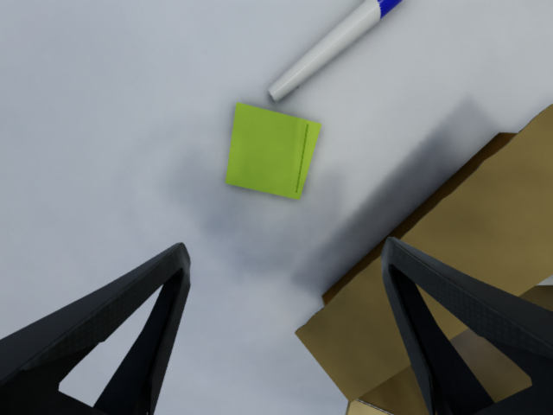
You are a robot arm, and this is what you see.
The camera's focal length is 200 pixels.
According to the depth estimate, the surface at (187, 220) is 22.5 cm from the camera.
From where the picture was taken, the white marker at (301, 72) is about 15.9 cm away.
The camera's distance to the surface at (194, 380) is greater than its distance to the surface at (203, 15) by 18.0 cm.
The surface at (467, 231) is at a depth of 13.0 cm.
